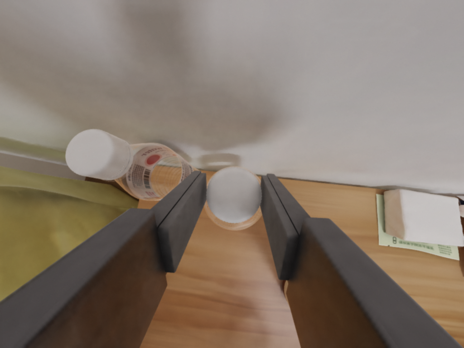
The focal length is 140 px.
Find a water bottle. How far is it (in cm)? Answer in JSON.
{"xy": [151, 174], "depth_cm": 12.3}
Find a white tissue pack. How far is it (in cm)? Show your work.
Pixel: (426, 219)
Edges: (420, 242), (427, 193)
Size in the image = √((427 − 420)² + (242 − 193)²) = 49 px
Real size ≈ 8.5 cm
Distance from the camera = focal length × real size ÷ size in the image = 140 × 8.5 ÷ 49 = 24.3 cm
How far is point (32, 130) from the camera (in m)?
0.19
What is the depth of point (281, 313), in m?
0.26
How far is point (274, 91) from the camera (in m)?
0.07
